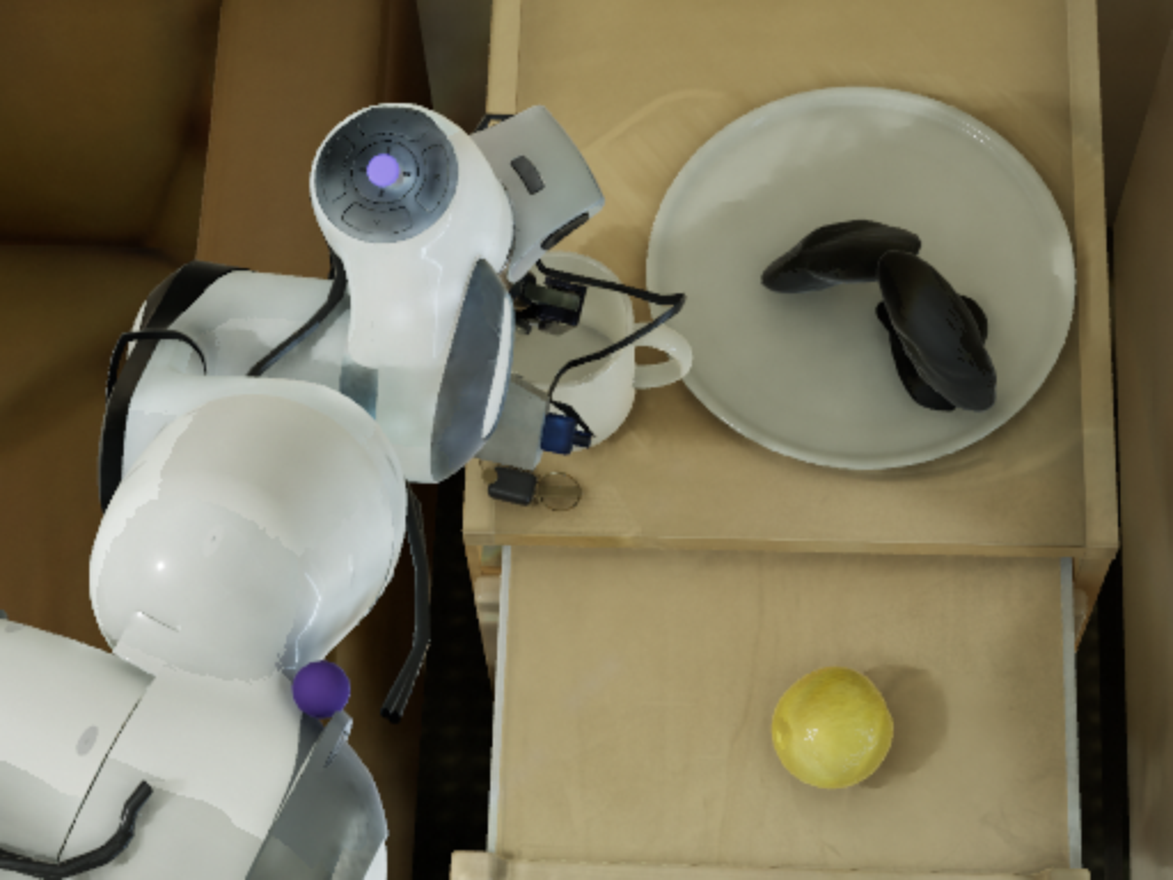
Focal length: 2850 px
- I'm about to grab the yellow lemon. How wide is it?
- Around 0.2 feet
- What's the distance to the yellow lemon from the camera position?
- Around 5.4 feet
